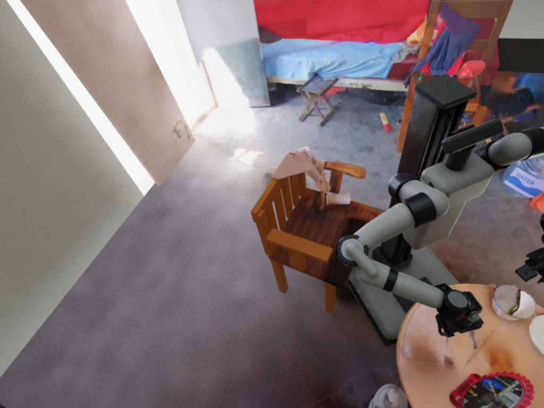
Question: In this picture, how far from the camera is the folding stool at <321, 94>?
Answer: 2.606 meters

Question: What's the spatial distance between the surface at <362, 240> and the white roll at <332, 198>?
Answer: 0.809 meters

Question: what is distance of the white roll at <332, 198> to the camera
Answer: 1.667 meters

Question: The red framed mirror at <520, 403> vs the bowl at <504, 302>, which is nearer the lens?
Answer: The red framed mirror

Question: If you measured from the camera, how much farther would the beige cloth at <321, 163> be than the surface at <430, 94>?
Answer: 0.687 meters

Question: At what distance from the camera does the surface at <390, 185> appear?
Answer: 1.026 meters

